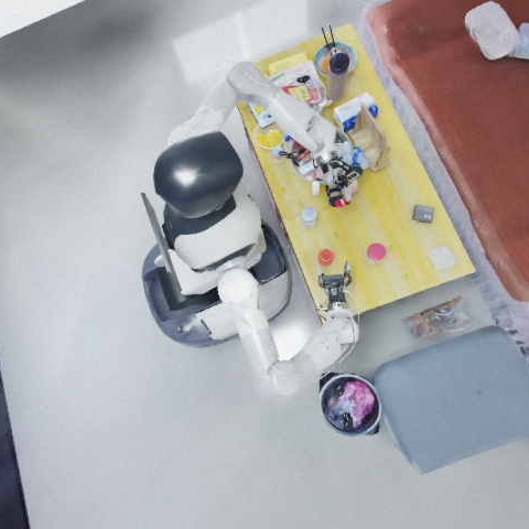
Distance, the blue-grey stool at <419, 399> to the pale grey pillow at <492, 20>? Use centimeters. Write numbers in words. One hundred seventy-five centimetres
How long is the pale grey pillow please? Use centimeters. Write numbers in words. Twenty-seven centimetres
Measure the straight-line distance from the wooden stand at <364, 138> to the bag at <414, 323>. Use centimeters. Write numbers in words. Ninety-two centimetres
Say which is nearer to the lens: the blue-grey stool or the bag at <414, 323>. The blue-grey stool
